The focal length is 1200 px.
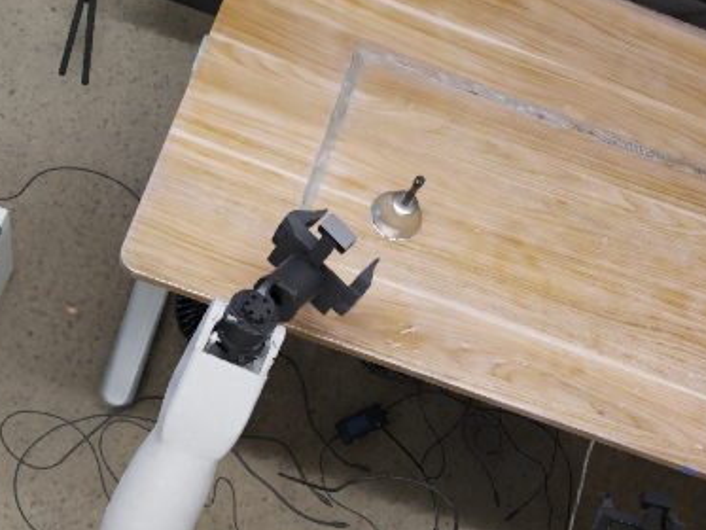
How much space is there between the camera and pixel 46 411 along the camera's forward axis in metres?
2.386

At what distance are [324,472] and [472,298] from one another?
2.873ft

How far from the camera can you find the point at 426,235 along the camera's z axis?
1.737 m

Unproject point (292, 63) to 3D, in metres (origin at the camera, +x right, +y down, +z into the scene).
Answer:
(-0.090, -0.300, 1.788)

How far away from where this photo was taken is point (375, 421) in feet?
8.109

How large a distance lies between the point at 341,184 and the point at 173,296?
2.941ft

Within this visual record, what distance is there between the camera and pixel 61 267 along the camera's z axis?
249.9 centimetres

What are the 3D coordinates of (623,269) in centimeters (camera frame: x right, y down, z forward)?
(40.2, 0.7, 179.2)

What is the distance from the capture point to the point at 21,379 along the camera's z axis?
239.8cm

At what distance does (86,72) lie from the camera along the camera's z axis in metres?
2.619

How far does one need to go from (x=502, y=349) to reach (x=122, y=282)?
1.078 m

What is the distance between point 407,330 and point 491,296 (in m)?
0.139

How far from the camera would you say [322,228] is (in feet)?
4.623

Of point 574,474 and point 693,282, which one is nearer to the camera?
point 693,282

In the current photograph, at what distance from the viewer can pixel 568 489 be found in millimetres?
2582
